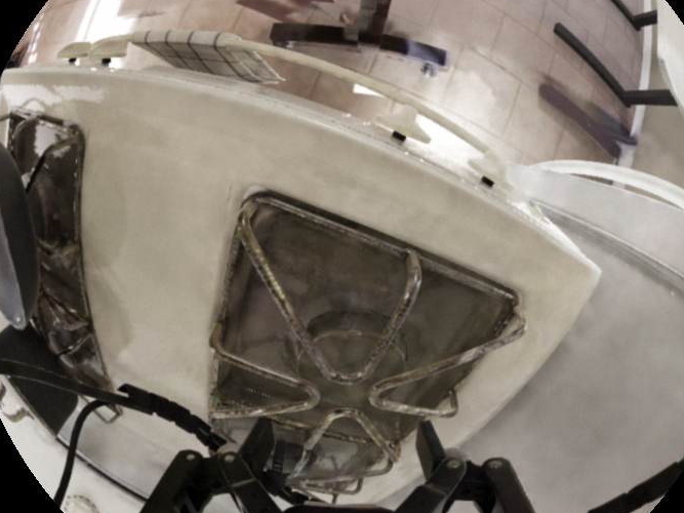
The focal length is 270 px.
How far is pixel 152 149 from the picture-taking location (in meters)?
0.148

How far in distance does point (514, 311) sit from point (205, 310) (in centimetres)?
24.0

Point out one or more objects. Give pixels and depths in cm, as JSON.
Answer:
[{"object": "refrigerator door", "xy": [593, 219], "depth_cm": 20.7}, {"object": "burner grate", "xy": [433, 368], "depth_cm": 16.7}, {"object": "stove knob", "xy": [118, 51], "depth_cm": 16.4}, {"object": "oven door handle", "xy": [471, 141], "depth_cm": 25.4}]

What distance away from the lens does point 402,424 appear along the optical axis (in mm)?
265

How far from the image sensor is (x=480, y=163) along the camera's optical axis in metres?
0.199

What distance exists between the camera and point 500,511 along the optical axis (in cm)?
5.7

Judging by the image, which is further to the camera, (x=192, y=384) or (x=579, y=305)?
(x=192, y=384)

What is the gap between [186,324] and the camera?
0.669ft

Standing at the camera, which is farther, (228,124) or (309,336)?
(309,336)

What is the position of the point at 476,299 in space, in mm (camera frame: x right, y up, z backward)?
(113, -37, -209)

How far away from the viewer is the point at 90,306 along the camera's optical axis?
0.209 m

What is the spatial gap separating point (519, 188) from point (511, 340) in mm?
204

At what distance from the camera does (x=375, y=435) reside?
20.1cm

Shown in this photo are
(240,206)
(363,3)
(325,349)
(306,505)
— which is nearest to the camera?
(306,505)

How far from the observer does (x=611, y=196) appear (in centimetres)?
18.3

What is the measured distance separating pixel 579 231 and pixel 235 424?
495mm

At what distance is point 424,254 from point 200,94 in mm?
173

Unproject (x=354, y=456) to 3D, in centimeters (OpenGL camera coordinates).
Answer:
(1.3, -28.5, -31.7)
